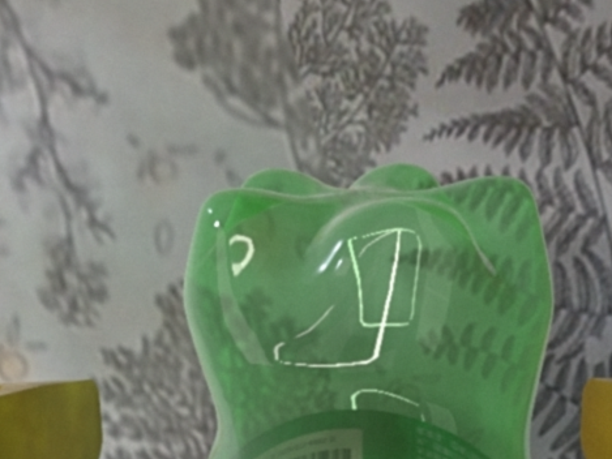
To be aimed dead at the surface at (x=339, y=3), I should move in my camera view up.
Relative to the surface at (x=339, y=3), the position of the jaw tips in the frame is lower.
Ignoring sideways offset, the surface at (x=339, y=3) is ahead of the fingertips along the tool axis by 34 mm.
